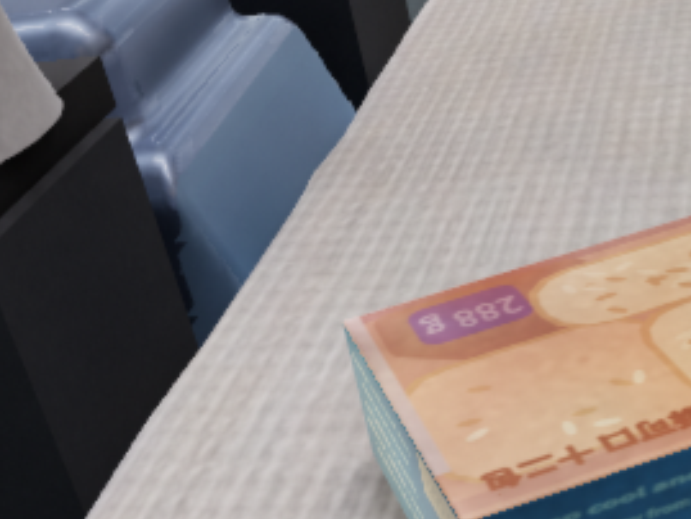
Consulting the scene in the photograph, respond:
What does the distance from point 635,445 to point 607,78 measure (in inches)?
12.85

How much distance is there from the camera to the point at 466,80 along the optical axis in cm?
60.8

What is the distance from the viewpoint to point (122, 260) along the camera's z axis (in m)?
0.663

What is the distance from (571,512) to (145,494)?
0.149 meters

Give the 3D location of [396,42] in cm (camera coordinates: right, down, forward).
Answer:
(4.3, -17.8, 110.4)

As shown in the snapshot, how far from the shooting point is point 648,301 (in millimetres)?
322

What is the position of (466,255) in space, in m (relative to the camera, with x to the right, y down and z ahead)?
(0.042, -0.001, 0.459)

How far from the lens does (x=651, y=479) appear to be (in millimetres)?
271

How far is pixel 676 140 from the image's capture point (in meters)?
0.503

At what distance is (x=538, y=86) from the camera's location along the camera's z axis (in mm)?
583

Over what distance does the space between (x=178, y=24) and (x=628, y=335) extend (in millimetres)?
574

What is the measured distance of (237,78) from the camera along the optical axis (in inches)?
33.35

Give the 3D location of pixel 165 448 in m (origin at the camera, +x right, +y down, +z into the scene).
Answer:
(-0.052, 0.055, 0.396)

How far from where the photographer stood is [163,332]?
69.7 cm

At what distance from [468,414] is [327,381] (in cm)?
11.5

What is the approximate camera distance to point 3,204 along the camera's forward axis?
593 millimetres
